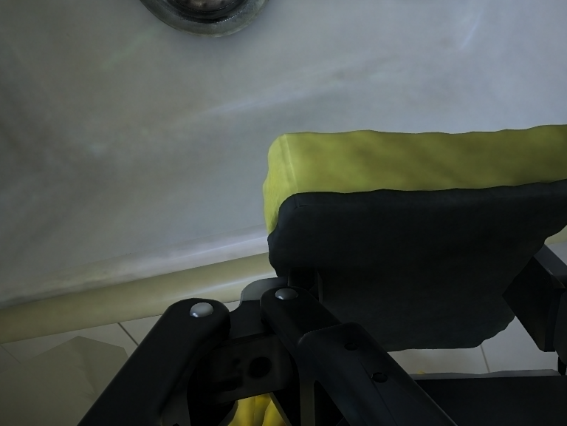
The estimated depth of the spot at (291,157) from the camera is 11 cm.
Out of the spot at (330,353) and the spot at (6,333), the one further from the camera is the spot at (6,333).
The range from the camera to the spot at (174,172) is 44 cm.
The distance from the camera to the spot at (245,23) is 41 cm.
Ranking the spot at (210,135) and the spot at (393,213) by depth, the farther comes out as the spot at (210,135).
